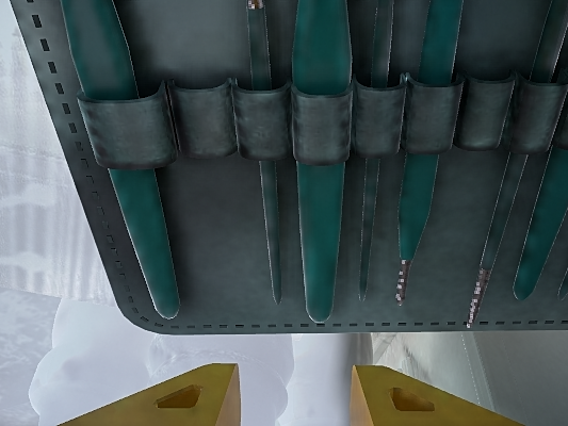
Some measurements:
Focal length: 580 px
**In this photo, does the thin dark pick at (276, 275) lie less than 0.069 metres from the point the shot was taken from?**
No

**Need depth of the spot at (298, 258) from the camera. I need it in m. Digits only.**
0.12

